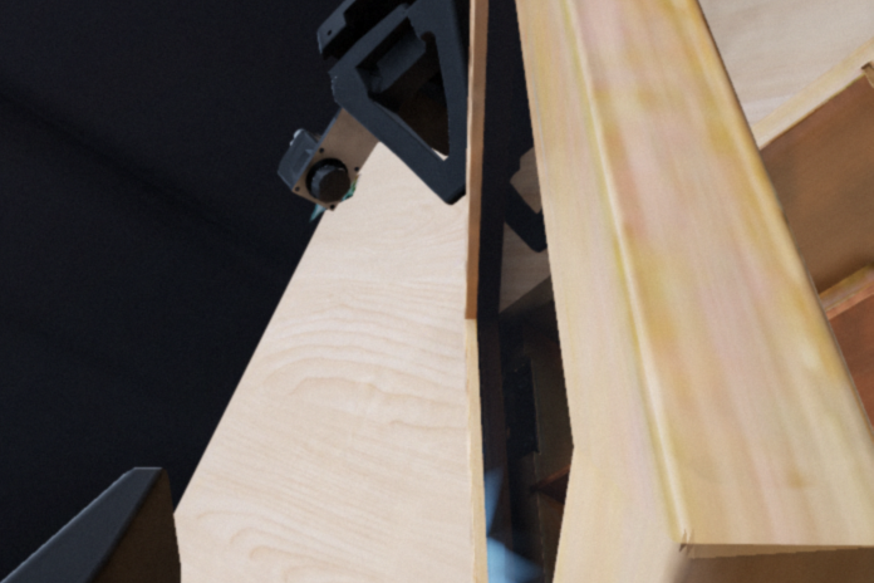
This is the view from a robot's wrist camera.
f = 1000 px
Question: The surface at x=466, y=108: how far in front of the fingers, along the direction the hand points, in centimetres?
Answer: 26.1 cm.

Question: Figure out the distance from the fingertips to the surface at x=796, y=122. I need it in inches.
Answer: 9.5 in.

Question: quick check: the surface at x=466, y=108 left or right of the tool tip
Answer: Right.

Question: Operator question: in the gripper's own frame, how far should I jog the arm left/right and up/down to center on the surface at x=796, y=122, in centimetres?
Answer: 11.4 cm right, 5.0 cm down.

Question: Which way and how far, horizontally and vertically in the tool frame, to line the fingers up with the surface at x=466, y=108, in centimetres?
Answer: 2.2 cm right, 6.7 cm down.

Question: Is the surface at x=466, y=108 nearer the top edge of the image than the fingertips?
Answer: Yes.

